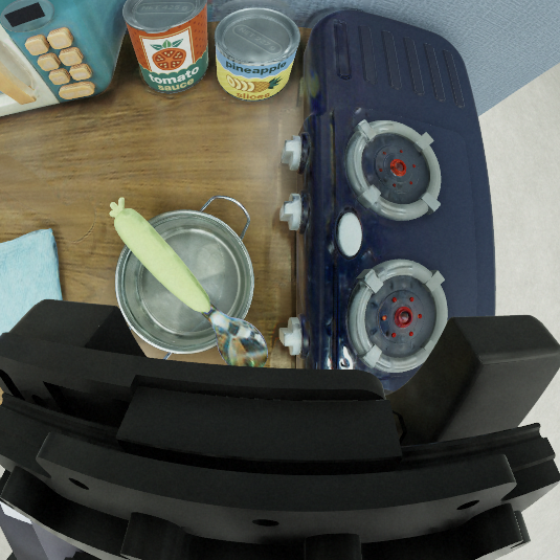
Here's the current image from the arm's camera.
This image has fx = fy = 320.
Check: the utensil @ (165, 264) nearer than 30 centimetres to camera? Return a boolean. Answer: true
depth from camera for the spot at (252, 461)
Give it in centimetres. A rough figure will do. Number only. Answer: 3
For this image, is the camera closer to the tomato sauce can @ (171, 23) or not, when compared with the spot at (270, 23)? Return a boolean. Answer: true
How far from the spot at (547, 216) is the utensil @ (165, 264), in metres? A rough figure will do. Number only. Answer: 1.63
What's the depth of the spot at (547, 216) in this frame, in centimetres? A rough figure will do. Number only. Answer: 110
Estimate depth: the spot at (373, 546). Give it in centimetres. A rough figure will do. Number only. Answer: 3
